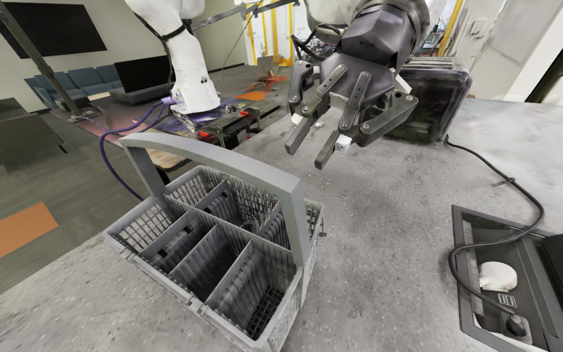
Depth of the grey cutlery box located at (194, 262) from the viewer? Measure in mm. Digits only.
204
Work out whether the spot at pixel (299, 63) or the black power cable located at (526, 230) is the more distant one.
black power cable located at (526, 230)
camera to the spot at pixel (407, 34) distance pls
Measure in mm. Digits only.
183
how far apart the grey cutlery box located at (194, 262) and the spot at pixel (407, 34)
Measure in mm. Digits only.
320
